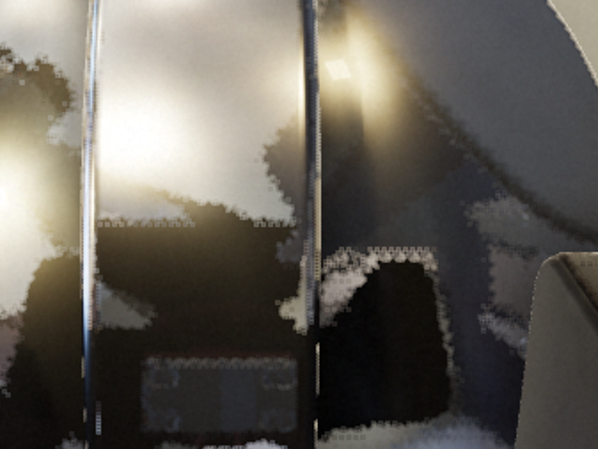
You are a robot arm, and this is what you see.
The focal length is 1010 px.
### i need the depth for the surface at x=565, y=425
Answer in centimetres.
6.2 centimetres.

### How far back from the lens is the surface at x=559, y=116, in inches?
3.6 inches.

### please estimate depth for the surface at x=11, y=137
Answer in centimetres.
8.4 centimetres.

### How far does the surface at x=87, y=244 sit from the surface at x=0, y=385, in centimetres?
3.7 centimetres.

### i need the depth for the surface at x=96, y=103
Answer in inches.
2.1 inches.

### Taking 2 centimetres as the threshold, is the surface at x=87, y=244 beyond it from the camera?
Yes.

